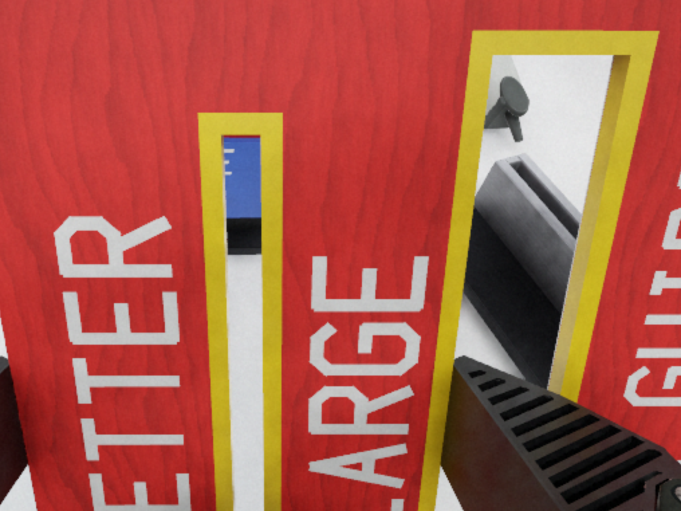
| measured depth of pixel (215, 211) | 11.8 cm |
| proximity winner pixel (680, 349) vs pixel (48, 26) | Pixel (48, 26) |
| pixel (345, 193) depth value | 12.0 cm |
| pixel (176, 280) camera range | 12.3 cm |
| pixel (609, 154) z distance from camera | 12.2 cm |
| distance from camera to pixel (633, 289) | 13.4 cm |
